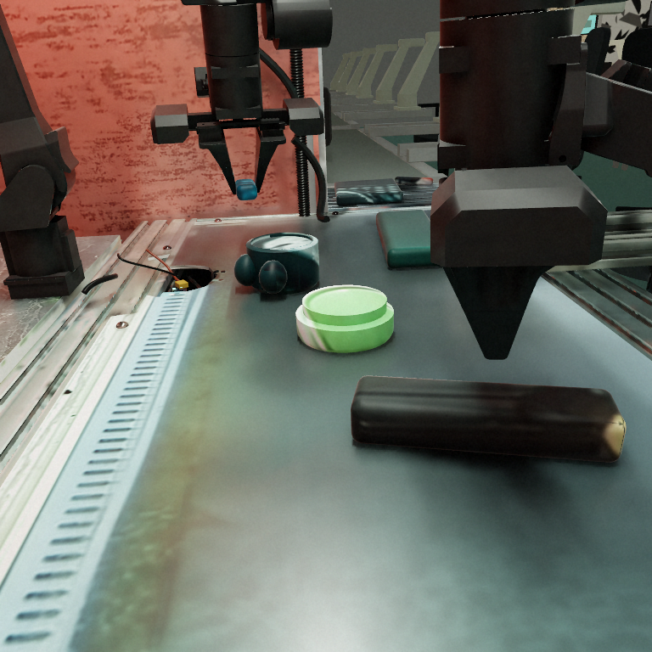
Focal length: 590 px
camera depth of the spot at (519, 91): 24.8 centimeters
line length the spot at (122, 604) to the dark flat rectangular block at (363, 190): 86.6 centimeters
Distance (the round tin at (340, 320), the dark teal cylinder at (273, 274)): 13.0 centimeters
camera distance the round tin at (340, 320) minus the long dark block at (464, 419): 13.3 centimeters
